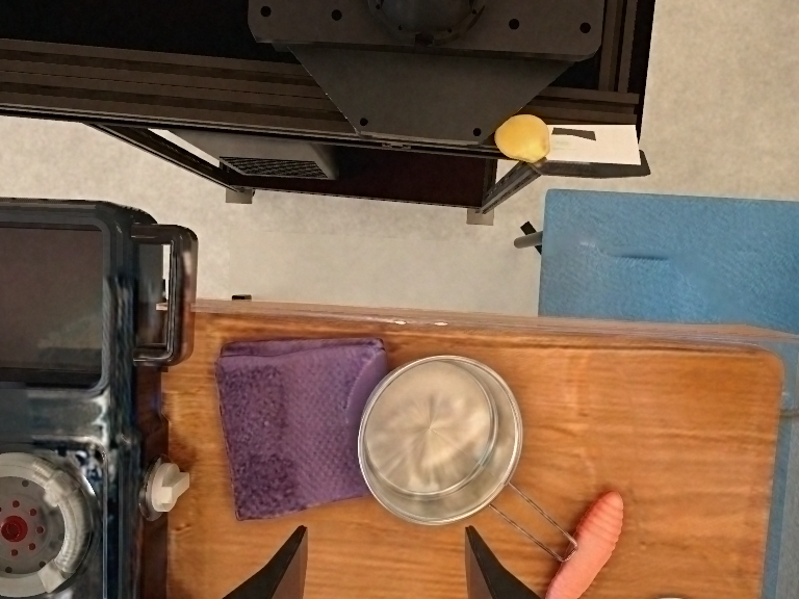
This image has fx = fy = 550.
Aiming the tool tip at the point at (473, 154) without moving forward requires 57 mm right and 180 mm up.
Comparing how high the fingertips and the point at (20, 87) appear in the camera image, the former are lower.
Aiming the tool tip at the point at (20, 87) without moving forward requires 240 mm left and 215 mm up.
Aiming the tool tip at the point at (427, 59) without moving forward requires 21 mm right and 222 mm up.
